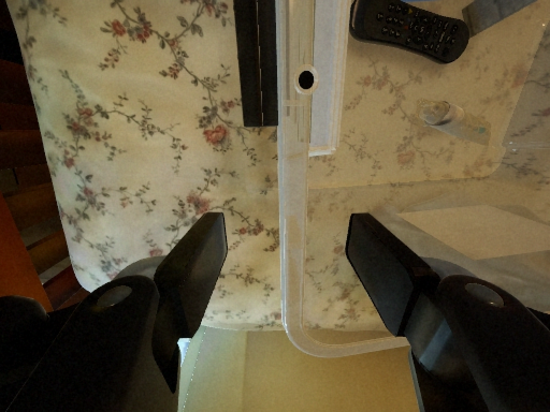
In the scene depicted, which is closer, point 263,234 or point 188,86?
point 188,86

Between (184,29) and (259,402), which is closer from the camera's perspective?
(184,29)

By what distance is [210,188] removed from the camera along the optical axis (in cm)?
30.8

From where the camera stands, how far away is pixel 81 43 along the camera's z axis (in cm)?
22.9

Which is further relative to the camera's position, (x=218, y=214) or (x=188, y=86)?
(x=188, y=86)

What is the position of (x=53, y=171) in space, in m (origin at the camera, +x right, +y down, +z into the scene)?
(-0.367, -0.058, 0.298)

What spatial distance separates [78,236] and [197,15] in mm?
412

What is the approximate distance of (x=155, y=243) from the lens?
0.324 meters

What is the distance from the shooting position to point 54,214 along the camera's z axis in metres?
0.341

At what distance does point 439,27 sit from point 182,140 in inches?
16.42

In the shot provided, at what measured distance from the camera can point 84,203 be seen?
30.3 cm

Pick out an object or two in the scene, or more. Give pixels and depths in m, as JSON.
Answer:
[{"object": "translucent cylinder", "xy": [433, 115], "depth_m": 0.295}, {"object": "black remote control", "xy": [393, 29], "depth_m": 0.255}]

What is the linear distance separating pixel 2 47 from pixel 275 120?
1.867 feet

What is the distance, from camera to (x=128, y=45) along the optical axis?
0.235 m

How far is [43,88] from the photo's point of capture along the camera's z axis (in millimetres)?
255

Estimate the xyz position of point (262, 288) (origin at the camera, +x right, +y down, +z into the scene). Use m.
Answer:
(-0.027, 0.179, 0.393)

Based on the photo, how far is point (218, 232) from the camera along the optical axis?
0.070 metres

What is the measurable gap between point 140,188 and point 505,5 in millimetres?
583
